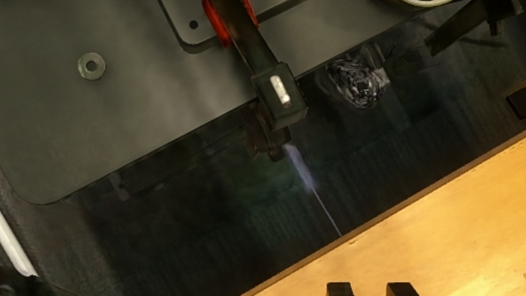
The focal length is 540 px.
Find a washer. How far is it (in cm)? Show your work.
Location: (81, 68)
Edges: (81, 56), (101, 76)
Apparent size = sqrt((101 - 81)^2 + (76 - 56)^2) = 28 px
Actual size ≈ 1.9 cm
Depth = focal length * actual size / apparent size = 540 * 1.9 / 28 = 36.6 cm
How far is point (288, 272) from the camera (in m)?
0.368
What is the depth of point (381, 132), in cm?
124.4
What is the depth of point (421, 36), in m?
1.256
